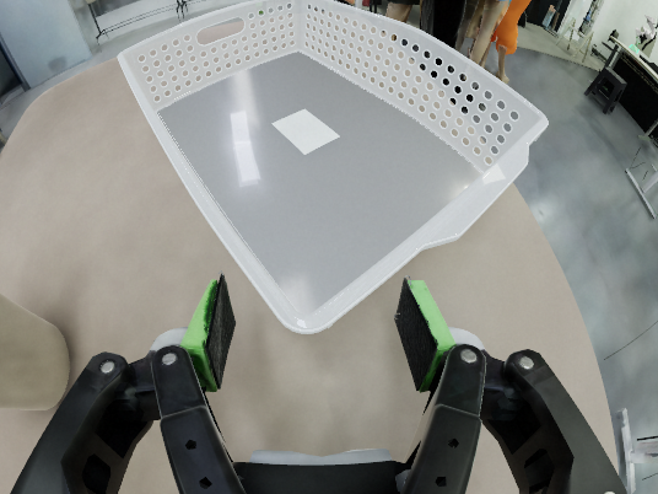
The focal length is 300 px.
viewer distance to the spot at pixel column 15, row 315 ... 10 cm
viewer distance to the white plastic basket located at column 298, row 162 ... 22 cm
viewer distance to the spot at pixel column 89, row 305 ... 16 cm
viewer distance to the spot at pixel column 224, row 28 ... 36 cm
